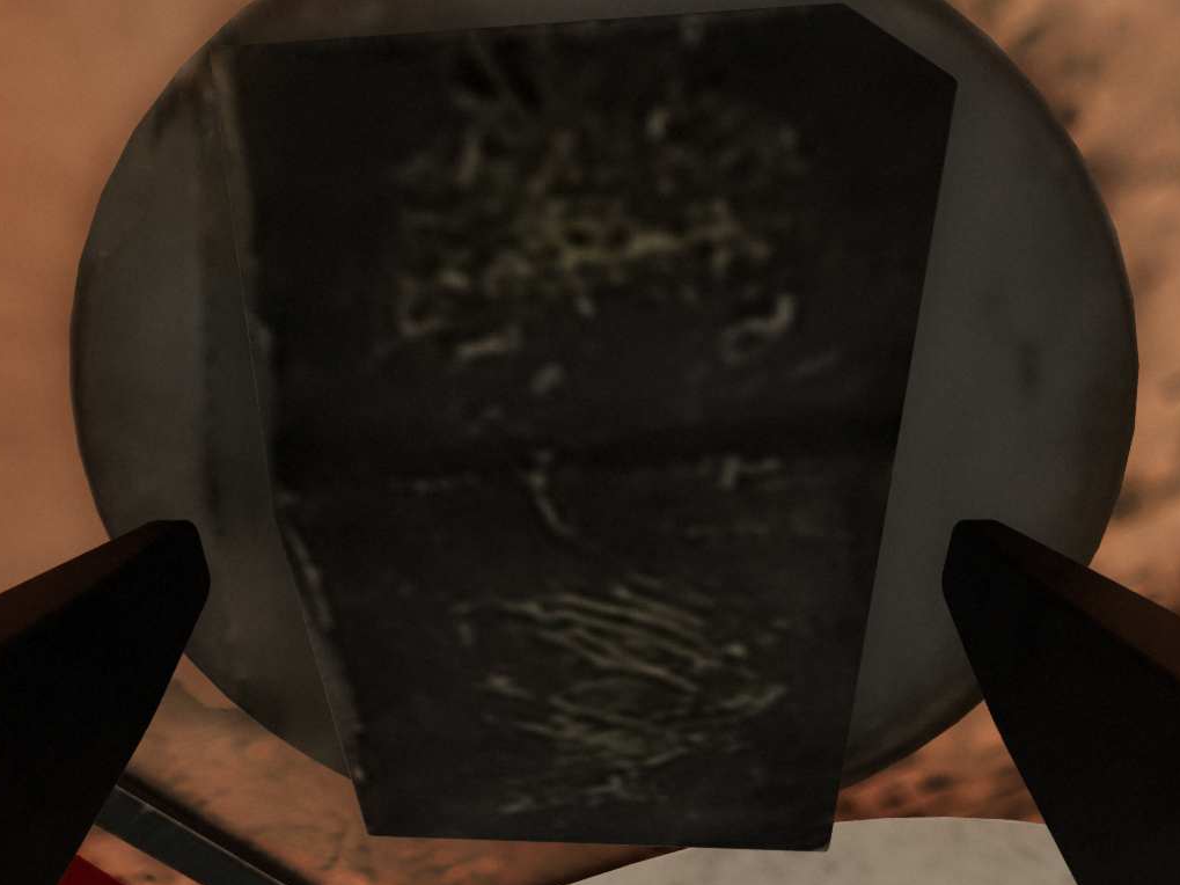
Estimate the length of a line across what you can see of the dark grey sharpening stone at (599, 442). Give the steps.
True size: about 6.8 cm
Opposite edges: (266, 466), (900, 422)
Apparent size = sqrt((900 - 266)^2 + (466 - 422)^2) = 636 px
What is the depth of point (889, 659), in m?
0.10
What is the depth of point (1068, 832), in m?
0.06
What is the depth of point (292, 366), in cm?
7.0
